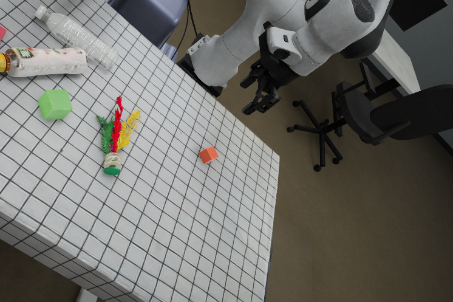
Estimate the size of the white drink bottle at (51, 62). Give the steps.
Actual size ≈ 19.1 cm
Endpoints: (6, 62), (87, 62)
Size in the image = 87 - 6 = 81 px
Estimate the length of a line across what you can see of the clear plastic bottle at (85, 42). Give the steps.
Actual size ≈ 20.7 cm
Endpoints: (43, 14), (115, 62)
Size in the image = √((115 - 43)² + (62 - 14)²) = 87 px
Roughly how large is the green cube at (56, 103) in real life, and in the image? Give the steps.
Actual size ≈ 6.9 cm
Endpoints: (39, 105), (70, 103)
Size in the image = √((70 - 39)² + (105 - 103)²) = 31 px
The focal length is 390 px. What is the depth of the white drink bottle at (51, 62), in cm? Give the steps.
Distance from the camera = focal length × actual size / size in the image = 390 × 19.1 / 81 = 92.0 cm
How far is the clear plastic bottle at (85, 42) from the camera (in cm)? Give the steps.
Distance from the camera = focal length × actual size / size in the image = 390 × 20.7 / 87 = 92.8 cm
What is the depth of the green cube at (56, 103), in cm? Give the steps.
Distance from the camera = focal length × actual size / size in the image = 390 × 6.9 / 31 = 86.8 cm
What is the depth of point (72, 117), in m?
0.916
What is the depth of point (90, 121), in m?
0.945
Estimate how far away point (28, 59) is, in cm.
83.5
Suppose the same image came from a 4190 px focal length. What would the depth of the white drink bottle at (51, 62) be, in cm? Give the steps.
Distance from the camera = focal length × actual size / size in the image = 4190 × 19.1 / 81 = 988.0 cm
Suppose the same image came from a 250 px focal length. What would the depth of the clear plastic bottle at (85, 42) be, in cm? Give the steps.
Distance from the camera = focal length × actual size / size in the image = 250 × 20.7 / 87 = 59.5 cm
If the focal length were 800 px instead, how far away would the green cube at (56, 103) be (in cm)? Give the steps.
Distance from the camera = focal length × actual size / size in the image = 800 × 6.9 / 31 = 178.1 cm
